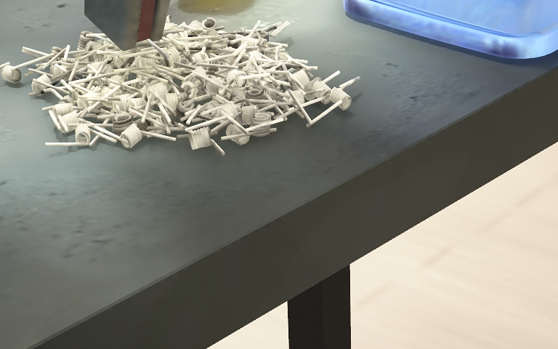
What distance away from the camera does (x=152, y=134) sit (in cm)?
38.4

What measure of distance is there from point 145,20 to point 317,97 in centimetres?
5.2

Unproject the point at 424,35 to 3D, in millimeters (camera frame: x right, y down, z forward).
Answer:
(44, -42, 444)

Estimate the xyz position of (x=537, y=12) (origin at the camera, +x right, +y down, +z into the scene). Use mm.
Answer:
(76, -47, 428)

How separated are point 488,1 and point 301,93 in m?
0.071

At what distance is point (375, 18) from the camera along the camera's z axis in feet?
1.494

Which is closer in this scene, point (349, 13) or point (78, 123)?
point (78, 123)

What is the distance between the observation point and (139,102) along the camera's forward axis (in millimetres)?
391

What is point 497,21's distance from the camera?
17.07 inches

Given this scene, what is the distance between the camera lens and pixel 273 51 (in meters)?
0.424

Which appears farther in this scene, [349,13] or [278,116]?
[349,13]

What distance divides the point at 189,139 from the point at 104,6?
4.6 cm

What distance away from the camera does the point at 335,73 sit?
0.409m

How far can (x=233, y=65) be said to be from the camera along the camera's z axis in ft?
1.320

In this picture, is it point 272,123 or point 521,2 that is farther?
point 521,2

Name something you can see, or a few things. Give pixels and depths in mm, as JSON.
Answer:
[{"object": "spring", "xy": [263, 34], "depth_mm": 442}]

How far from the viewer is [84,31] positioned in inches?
17.42

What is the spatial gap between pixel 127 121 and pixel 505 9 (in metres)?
0.121
